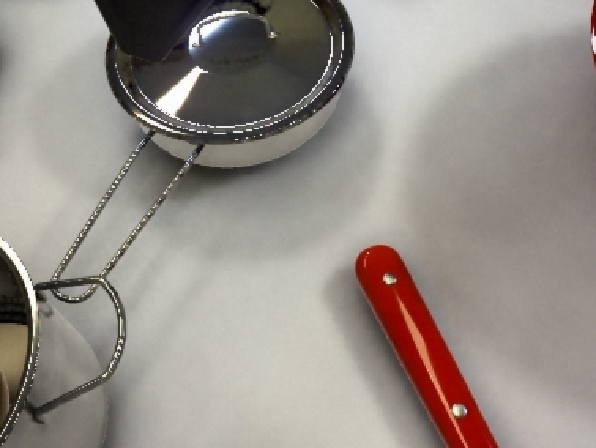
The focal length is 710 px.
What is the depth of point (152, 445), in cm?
23.2
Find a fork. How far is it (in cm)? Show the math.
Position in the image: (464, 447)
Endpoints: (419, 395), (461, 374)
Span in the image = √((461 − 419)² + (395 − 374)²) = 47 px
True span ≈ 1.5 cm
Depth = focal length × true span ÷ span in the image = 710 × 1.5 ÷ 47 = 22.7 cm
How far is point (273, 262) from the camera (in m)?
0.265
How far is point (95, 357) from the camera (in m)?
0.240
